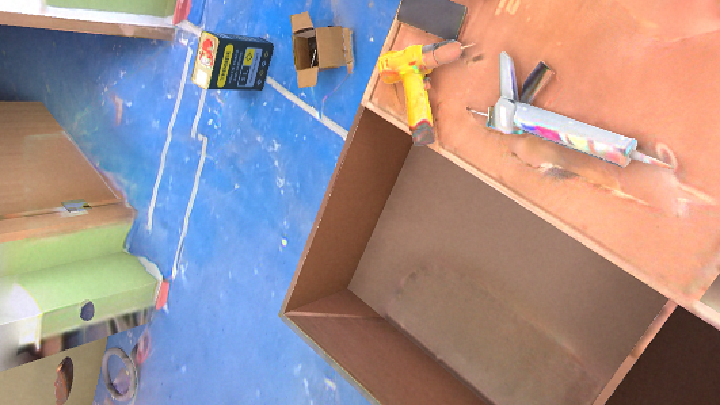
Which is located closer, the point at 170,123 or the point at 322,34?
the point at 322,34

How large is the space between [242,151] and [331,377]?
84.8 centimetres

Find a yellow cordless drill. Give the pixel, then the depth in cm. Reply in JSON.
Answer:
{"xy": [423, 58], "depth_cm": 125.3}

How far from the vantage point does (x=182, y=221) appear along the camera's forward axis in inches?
95.51

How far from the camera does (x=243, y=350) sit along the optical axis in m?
2.308

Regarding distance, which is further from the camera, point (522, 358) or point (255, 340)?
point (255, 340)

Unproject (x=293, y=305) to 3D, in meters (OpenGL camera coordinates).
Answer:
(-0.187, -0.290, -1.710)

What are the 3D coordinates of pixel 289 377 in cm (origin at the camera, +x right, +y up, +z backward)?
(-25.3, -62.5, -217.7)

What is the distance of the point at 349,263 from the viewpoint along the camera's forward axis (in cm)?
183.3

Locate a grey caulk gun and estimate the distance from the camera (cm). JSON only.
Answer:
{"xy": [543, 126], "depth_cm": 112.3}

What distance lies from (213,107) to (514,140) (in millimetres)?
1343

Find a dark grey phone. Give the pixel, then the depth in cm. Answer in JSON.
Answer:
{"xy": [448, 27], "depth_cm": 125.3}

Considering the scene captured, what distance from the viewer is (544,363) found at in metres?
1.566

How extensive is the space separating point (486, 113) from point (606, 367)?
28.09 inches

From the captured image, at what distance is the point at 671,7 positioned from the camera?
3.337 ft

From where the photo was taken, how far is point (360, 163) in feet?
5.081

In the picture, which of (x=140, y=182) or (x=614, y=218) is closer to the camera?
(x=614, y=218)

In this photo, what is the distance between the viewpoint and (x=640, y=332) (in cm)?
141.4

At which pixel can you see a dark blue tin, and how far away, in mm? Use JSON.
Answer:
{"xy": [223, 67], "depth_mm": 1885}

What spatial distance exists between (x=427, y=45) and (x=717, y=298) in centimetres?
73.2

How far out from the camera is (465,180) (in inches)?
64.11
